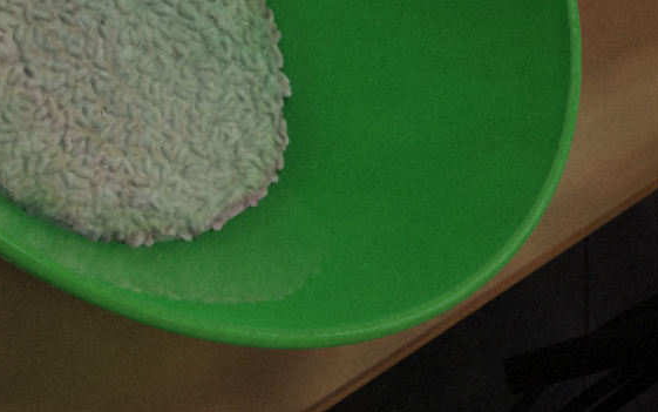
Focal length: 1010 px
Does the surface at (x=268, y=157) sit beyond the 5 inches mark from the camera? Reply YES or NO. YES
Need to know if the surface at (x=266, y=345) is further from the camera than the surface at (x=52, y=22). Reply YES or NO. NO
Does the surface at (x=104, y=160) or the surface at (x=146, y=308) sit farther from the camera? the surface at (x=104, y=160)
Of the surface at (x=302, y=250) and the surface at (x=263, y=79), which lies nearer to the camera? the surface at (x=302, y=250)
